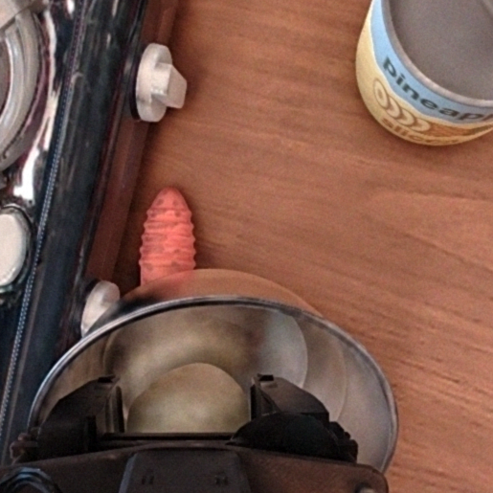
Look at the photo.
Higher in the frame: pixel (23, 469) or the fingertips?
the fingertips
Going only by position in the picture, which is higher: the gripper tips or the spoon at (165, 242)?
the spoon at (165, 242)
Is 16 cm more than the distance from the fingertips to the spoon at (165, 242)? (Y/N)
Y
